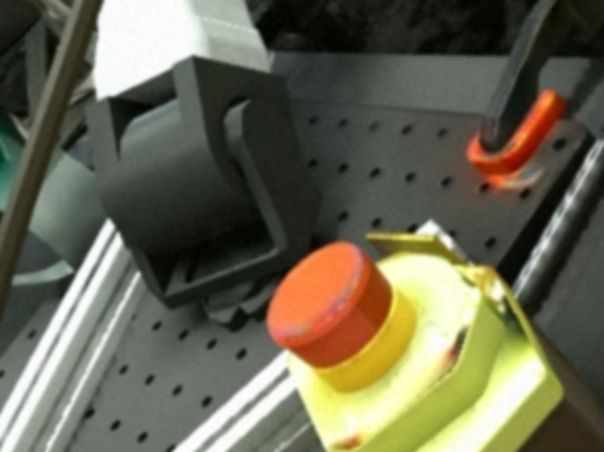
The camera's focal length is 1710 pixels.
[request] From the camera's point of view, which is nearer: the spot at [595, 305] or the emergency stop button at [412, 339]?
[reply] emergency stop button at [412, 339]
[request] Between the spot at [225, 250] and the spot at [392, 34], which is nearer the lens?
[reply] spot at [225, 250]
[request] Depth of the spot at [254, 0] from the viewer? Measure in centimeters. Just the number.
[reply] 117.8
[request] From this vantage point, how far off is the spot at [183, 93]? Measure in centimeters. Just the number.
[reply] 71.5
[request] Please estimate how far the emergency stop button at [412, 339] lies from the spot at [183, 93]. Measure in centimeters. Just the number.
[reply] 21.6
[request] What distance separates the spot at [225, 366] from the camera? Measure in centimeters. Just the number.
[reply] 73.1
